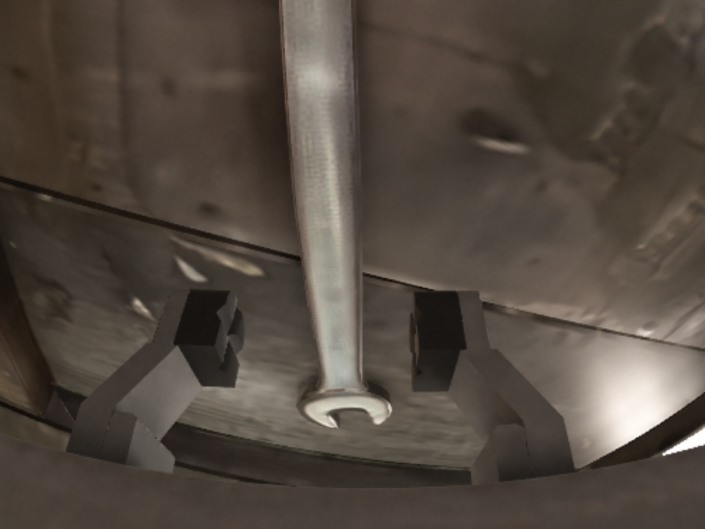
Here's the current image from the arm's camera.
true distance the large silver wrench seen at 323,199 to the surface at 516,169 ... 0.049 meters.
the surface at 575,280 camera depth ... 0.136 meters.
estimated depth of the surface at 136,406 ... 0.082 meters.
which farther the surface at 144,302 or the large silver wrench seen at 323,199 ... The surface at 144,302.
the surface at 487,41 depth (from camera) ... 0.083 meters.
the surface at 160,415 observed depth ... 0.090 meters.
